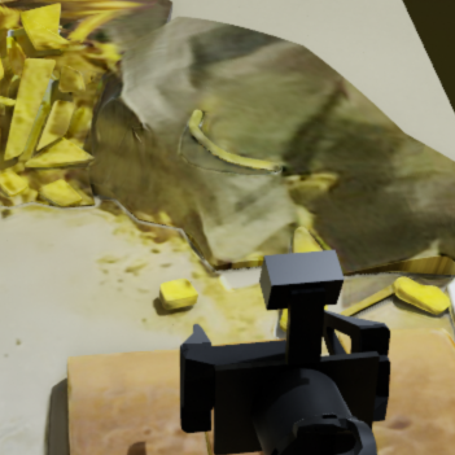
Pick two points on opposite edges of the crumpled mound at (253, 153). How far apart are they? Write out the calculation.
Actual size ≈ 37.5 cm
Edges: (112, 64), (444, 274)
Size in pixels = √((444 - 112)² + (274 - 64)²) = 393 px
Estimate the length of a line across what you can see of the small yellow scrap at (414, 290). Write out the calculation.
Actual size ≈ 5.2 cm
Edges: (394, 281), (448, 306)
Size in pixels = √((448 - 394)² + (306 - 281)²) = 60 px
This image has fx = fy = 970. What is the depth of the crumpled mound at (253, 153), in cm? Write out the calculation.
Distance from the camera = focal length × actual size / size in pixels = 970 × 37.5 / 393 = 92.6 cm
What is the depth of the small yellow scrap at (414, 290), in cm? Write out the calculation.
Distance from the camera = focal length × actual size / size in pixels = 970 × 5.2 / 60 = 84.1 cm
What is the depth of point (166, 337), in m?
0.848
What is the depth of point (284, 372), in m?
0.593
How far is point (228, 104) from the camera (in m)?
0.925
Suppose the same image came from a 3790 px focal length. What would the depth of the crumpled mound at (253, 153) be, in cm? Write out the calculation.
Distance from the camera = focal length × actual size / size in pixels = 3790 × 37.5 / 393 = 361.6 cm
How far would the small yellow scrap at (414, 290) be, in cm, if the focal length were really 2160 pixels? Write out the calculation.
Distance from the camera = focal length × actual size / size in pixels = 2160 × 5.2 / 60 = 187.2 cm
